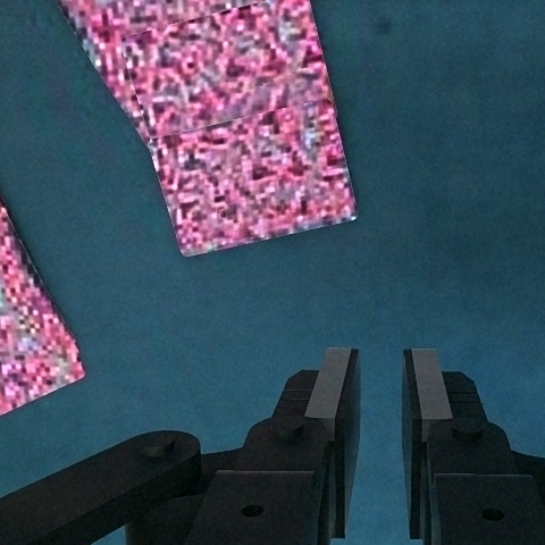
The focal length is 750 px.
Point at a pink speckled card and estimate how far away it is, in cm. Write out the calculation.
Position in the image: (294, 161)
Edges: (164, 199), (345, 157)
Size in the image = √((345 - 164)² + (199 - 157)²) = 186 px
Actual size ≈ 8.6 cm
Depth = focal length · actual size / size in the image = 750 · 8.6 / 186 = 34.7 cm
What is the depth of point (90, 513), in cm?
9.3
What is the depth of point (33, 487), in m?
0.10
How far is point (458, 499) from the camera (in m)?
0.09
